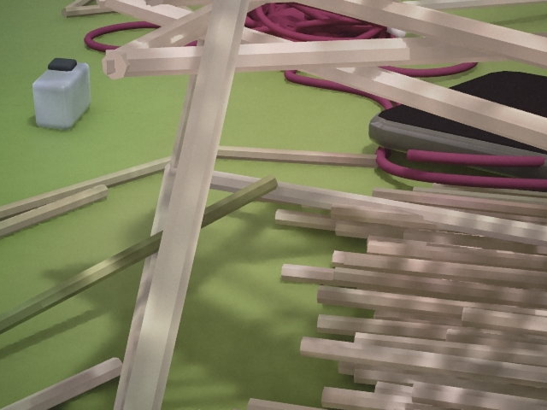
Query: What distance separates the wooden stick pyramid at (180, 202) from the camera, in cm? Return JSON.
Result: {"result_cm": 17.8}
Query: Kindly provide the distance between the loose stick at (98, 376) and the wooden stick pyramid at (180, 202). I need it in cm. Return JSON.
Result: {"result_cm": 9.7}
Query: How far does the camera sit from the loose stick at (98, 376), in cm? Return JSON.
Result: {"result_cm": 26.7}
